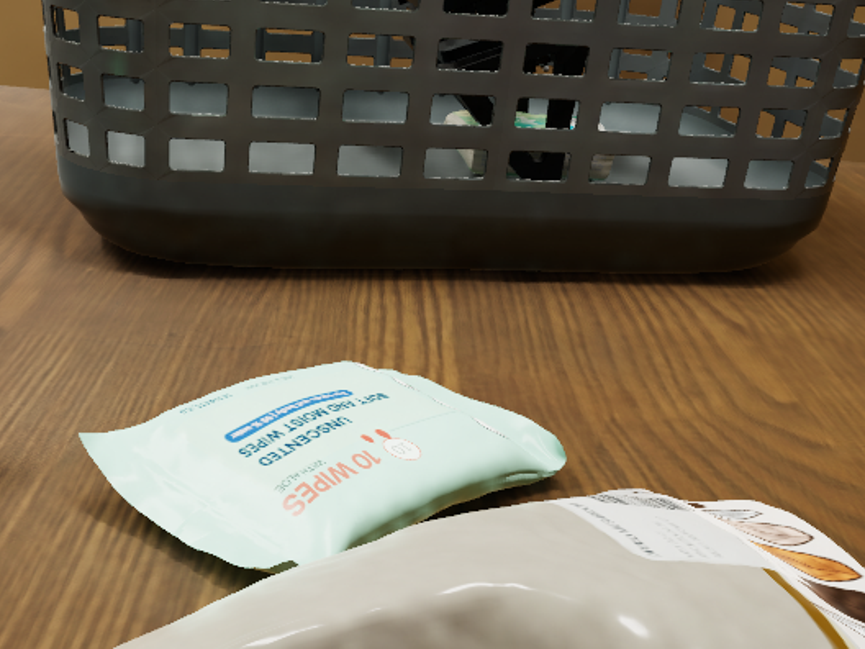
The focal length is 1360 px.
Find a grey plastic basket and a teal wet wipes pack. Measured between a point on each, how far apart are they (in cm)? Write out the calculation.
Grey plastic basket: at (359, 143), depth: about 54.7 cm
Teal wet wipes pack: at (284, 444), depth: about 35.8 cm
Gap across the image: about 10.5 cm
Depth gap = 54.7 - 35.8 = 18.9 cm
Total distance = sqrt(gap across the image^2 + depth gap^2) = sqrt(10.5^2 + 18.9^2) = 21.6 cm
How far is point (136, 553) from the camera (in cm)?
34.5
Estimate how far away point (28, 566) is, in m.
0.335
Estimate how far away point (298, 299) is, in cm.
54.9
